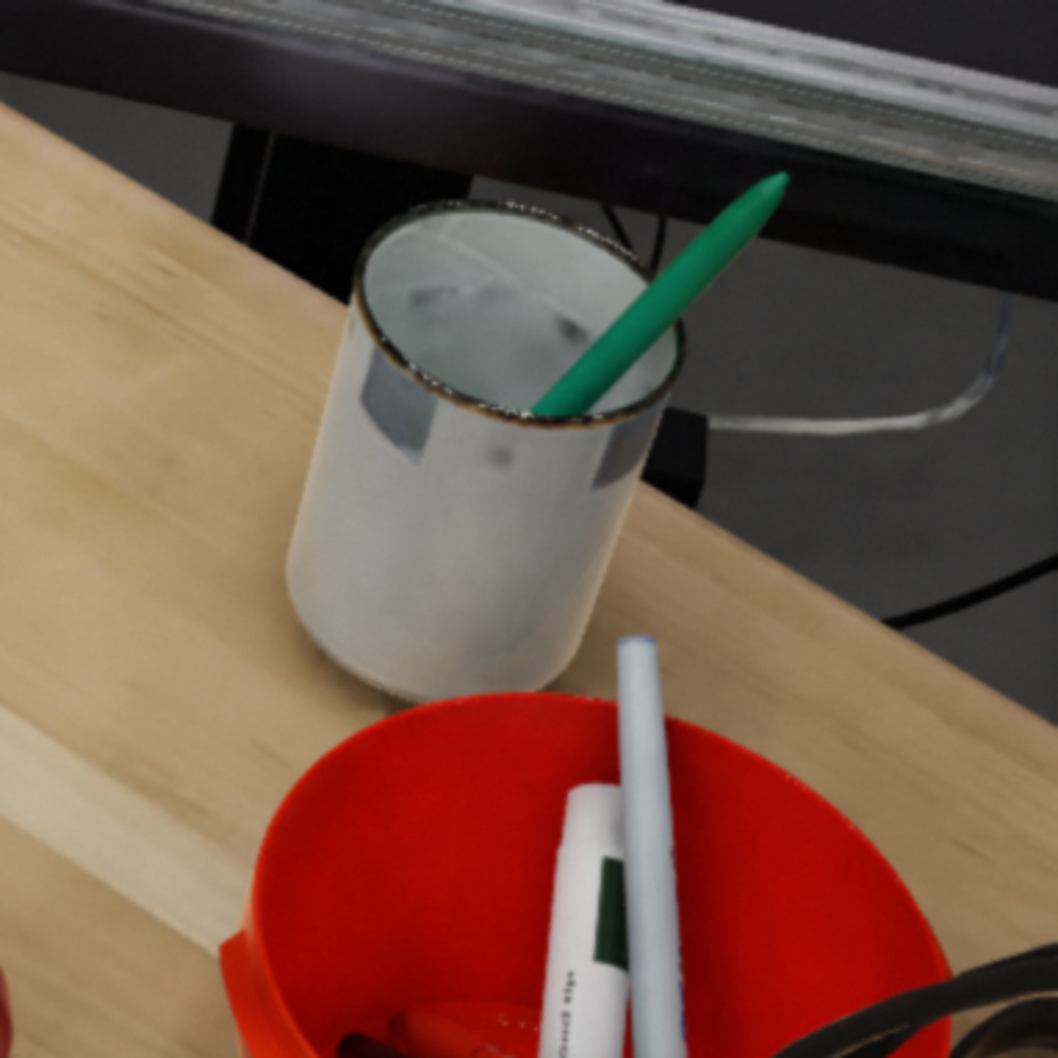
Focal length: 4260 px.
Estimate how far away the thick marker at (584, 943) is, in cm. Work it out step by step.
True size: about 1.6 cm
Edges: (548, 940), (628, 947)
Size in the image = sqrt((628 - 548)^2 + (947 - 940)^2) = 80 px
Depth = focal length * true size / size in the image = 4260 * 1.6 / 80 = 85.2 cm
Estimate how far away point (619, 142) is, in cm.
122.9
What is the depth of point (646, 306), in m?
0.92
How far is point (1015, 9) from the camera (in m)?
1.30
